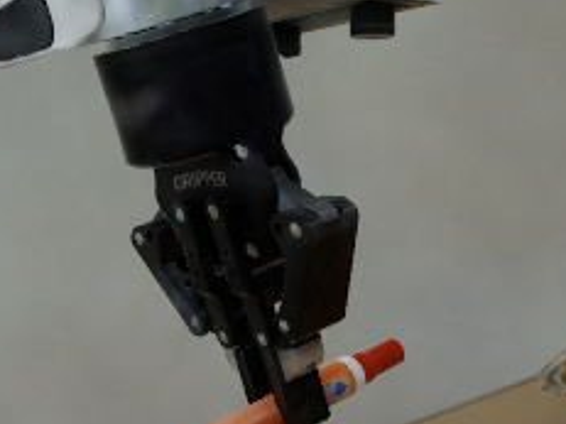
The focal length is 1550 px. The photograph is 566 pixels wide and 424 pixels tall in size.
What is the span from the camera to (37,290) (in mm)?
943

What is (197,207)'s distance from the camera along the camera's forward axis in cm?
66.1

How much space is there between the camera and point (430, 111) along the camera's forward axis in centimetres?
104.4

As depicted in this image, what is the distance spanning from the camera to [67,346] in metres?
0.953

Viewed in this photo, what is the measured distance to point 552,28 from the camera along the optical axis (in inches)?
42.42

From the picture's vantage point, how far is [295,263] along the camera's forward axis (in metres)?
0.616

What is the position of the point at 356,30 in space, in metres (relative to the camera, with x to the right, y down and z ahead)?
(0.031, -0.077, 0.666)

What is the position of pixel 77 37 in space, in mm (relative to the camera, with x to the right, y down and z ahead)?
(-82, -70, 618)

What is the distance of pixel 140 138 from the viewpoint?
2.065 ft

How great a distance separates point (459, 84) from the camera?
1052mm

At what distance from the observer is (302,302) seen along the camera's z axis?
24.49 inches
